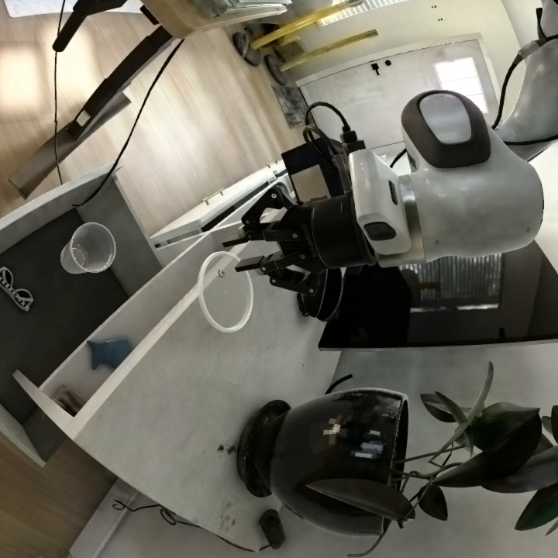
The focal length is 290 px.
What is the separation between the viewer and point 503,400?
515mm

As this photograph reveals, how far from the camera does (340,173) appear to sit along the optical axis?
0.264 m

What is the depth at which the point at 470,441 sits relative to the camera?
204 mm

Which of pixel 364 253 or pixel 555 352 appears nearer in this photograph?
pixel 364 253

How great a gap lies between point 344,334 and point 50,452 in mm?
624

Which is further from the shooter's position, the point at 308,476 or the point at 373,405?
the point at 373,405

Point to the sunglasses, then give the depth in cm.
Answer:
[5, 282], 43.8 cm

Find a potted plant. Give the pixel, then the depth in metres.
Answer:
[356,489], 0.234 metres

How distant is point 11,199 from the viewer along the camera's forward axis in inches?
21.74

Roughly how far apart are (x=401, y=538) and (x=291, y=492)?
1.074 ft

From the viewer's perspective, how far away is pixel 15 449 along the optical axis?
1.483 feet

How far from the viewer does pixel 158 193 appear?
1.053 metres

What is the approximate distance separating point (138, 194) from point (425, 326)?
101.3 centimetres

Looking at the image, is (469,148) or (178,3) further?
(178,3)

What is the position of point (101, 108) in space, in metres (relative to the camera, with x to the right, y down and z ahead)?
(-0.451, -0.461, 0.570)

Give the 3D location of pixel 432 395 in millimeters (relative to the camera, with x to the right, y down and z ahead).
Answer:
(260, 188, 411)

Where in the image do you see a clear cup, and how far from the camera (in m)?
[91,237], 0.609 m

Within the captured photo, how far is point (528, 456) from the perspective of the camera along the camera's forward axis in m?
0.172

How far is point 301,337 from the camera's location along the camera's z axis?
613 mm

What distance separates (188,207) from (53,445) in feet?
3.437
